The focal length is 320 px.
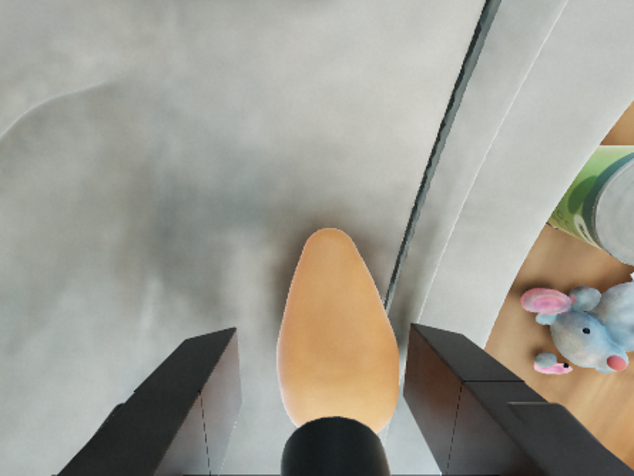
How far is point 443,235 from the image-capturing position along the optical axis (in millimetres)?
88

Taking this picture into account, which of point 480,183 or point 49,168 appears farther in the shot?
point 480,183

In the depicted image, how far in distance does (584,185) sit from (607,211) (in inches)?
0.60

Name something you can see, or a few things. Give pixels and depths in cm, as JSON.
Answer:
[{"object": "blue grey plush mouse", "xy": [586, 344], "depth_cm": 16.3}, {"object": "orange carrot", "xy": [322, 339], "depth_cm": 7.5}]

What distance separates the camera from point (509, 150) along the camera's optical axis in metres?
0.08

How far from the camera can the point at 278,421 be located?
108mm

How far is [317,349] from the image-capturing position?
0.07 metres

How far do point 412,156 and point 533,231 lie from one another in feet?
0.16

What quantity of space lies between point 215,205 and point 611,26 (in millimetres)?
95

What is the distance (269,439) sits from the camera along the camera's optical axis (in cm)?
10.8

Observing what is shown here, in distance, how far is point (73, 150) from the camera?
7.1 cm

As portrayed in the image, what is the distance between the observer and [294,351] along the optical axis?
77 millimetres

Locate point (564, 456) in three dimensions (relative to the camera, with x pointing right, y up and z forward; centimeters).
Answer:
(3.6, -3.2, 4.7)

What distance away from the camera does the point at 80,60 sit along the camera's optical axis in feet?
0.19

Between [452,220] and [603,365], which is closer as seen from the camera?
[452,220]

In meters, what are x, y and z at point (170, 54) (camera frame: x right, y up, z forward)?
(-0.031, 0.039, 0.070)

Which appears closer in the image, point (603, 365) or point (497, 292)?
point (497, 292)
